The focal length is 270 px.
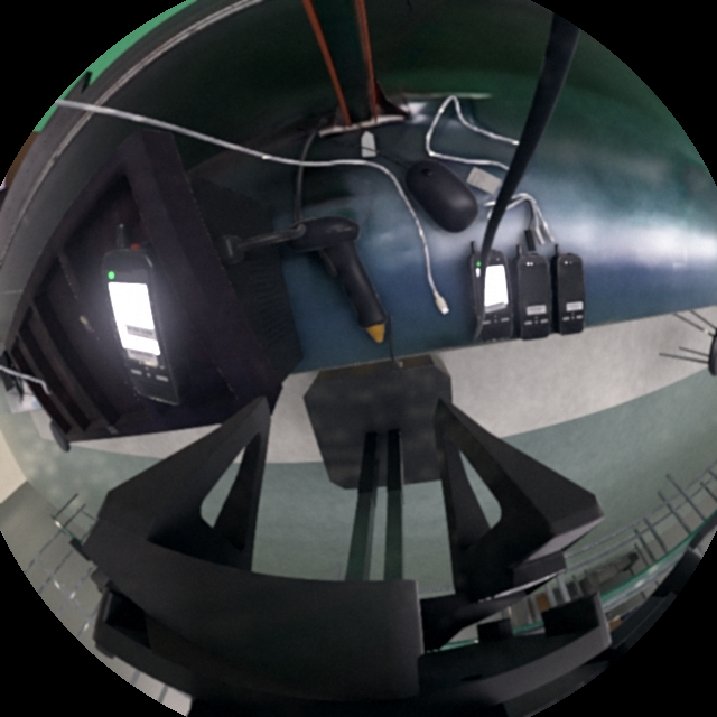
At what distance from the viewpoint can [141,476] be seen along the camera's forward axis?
4.9 cm

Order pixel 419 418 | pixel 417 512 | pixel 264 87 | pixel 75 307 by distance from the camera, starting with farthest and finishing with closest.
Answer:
pixel 417 512 → pixel 419 418 → pixel 264 87 → pixel 75 307

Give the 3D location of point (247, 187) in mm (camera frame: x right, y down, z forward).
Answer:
(-171, -263, 340)

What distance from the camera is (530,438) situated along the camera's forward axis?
135.5cm

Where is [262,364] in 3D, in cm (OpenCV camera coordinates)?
(-7.3, 0.5, 19.9)

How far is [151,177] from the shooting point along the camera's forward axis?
101 mm

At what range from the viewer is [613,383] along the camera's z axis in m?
1.182

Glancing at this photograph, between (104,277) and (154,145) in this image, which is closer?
(154,145)

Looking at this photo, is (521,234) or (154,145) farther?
(521,234)

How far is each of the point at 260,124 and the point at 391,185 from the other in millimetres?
241

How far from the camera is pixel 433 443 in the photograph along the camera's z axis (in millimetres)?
1124

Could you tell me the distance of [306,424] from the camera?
1454mm

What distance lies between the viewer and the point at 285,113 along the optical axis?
0.295 metres

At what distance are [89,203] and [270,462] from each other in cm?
171.0

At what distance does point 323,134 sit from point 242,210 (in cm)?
17.9

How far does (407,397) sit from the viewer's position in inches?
41.83

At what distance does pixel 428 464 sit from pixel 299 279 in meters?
1.067
